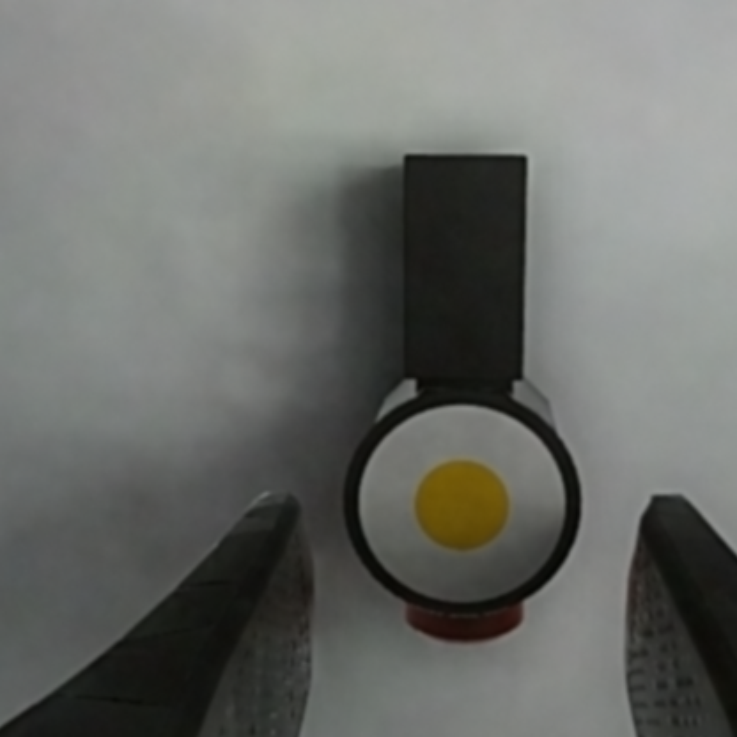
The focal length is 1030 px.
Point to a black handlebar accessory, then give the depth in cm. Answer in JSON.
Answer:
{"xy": [465, 498], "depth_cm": 11.9}

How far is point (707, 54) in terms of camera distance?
0.138m

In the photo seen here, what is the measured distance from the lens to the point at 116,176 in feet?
0.495

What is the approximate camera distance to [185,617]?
3.58 inches

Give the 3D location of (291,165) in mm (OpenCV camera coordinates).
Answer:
(-11, -29, 148)

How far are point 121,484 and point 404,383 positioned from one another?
0.156 ft

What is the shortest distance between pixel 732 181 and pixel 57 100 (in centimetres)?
9.6

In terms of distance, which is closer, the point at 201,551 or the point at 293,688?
the point at 293,688

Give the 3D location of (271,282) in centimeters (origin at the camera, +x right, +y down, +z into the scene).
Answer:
(-1.4, -1.3, 15.1)

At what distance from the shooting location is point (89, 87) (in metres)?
0.149

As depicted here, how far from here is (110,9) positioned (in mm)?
146

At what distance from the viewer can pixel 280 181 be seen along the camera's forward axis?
148mm

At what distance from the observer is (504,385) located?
0.409 feet

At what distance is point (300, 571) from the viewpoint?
113 millimetres

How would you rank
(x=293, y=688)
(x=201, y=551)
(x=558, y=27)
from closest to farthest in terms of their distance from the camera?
(x=293, y=688)
(x=558, y=27)
(x=201, y=551)

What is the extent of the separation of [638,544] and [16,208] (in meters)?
0.101

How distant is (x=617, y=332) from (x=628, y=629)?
0.048m
